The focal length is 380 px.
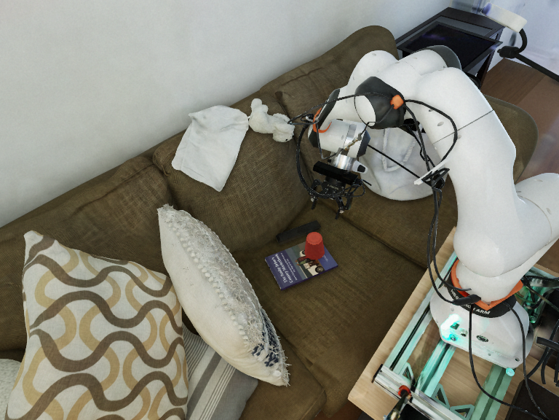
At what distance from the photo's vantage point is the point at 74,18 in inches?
40.23

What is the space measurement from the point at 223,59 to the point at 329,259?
2.812ft

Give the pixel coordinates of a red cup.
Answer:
[316, 249]

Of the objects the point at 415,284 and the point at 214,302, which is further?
the point at 415,284

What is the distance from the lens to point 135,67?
1.21 metres

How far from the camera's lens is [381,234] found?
1.47 m

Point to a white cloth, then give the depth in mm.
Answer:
(207,133), 1302 mm

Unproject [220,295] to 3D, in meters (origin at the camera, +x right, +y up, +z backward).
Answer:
(-0.135, -0.194, -0.863)

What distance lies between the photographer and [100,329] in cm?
79.9

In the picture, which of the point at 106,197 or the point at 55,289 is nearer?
the point at 55,289

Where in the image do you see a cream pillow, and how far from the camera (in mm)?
(199,282), 922 mm

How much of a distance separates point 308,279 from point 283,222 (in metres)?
0.26

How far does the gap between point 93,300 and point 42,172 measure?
0.58 m

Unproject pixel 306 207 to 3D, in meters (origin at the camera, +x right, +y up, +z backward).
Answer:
(0.113, 0.011, -1.610)

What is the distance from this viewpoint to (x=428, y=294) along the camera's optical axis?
0.97 m

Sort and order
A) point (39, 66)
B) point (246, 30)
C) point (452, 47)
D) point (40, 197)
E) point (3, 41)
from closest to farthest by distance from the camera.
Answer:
point (3, 41), point (39, 66), point (40, 197), point (246, 30), point (452, 47)

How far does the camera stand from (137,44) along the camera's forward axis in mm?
1181

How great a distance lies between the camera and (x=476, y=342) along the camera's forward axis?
33.49 inches

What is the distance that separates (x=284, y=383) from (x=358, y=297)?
0.37 m

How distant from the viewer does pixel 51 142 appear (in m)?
1.14

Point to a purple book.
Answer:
(299, 267)
